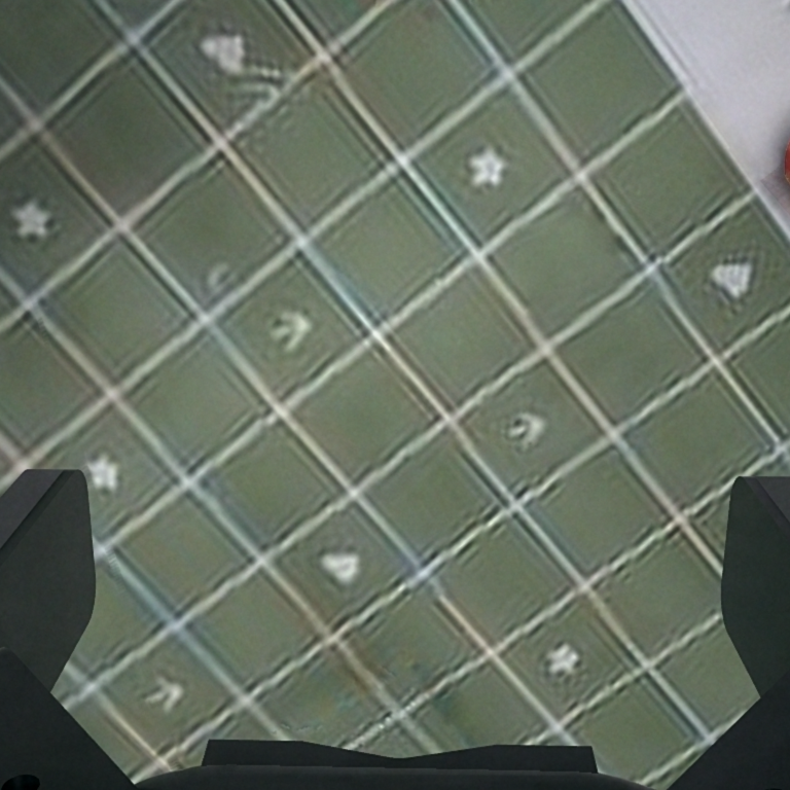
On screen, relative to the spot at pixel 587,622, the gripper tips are higher.
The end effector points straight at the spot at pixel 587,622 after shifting 7.7 cm right and 17.8 cm down.
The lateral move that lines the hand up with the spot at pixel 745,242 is 12.9 cm right.
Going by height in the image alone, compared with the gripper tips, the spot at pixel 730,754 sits lower.
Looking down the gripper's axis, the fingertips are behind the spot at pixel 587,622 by 28.7 cm.
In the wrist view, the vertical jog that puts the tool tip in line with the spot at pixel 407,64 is 5.3 cm up.
